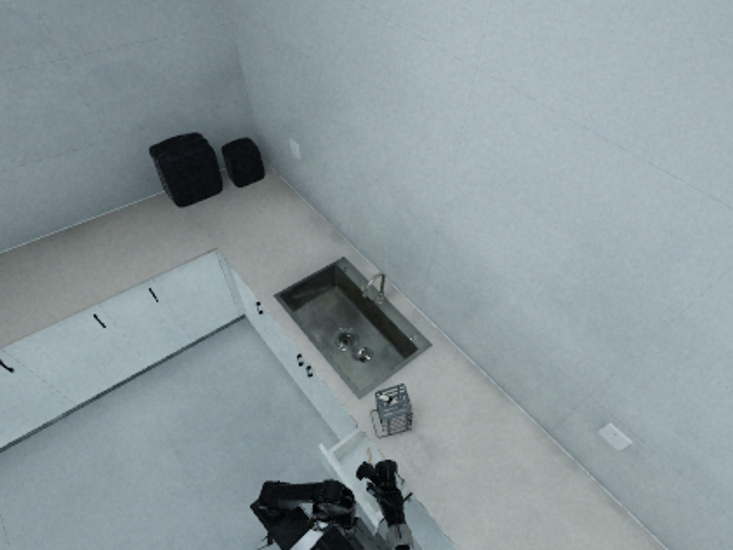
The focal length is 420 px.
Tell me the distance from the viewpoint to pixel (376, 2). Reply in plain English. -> It's 1.36 m away.
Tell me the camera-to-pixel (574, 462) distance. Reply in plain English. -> About 1.62 m.
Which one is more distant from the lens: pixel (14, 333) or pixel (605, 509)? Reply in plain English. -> Pixel (14, 333).
